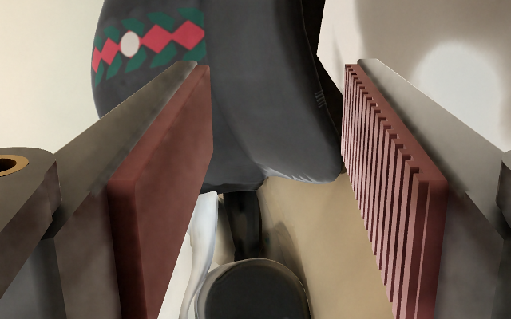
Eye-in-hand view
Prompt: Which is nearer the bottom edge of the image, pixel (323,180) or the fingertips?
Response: Pixel (323,180).

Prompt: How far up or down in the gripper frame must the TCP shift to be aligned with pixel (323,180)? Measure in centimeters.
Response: 5.2 down

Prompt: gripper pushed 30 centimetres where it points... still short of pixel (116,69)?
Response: No.

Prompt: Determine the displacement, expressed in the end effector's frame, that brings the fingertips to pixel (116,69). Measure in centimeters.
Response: 7.7 left, 1.7 down and 13.3 forward

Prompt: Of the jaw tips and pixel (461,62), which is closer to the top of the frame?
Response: Pixel (461,62).

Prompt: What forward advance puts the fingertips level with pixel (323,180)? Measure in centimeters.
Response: 8.2

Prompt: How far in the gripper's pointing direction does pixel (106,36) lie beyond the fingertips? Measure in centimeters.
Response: 14.1

